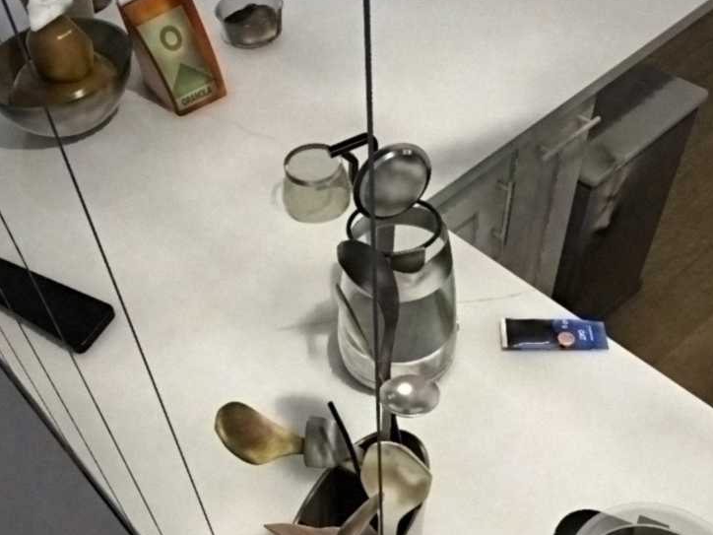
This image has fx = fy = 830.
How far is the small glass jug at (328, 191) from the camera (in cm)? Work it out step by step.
Real size ≈ 11.7 cm
Edges: (320, 143), (334, 218)
Apparent size = √((334 − 320)² + (218 − 143)²) = 76 px
Depth = focal length × real size ÷ apparent size = 830 × 11.7 ÷ 76 = 127.8 cm
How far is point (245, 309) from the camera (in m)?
1.202
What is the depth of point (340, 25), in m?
1.625
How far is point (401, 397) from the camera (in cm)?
86.7
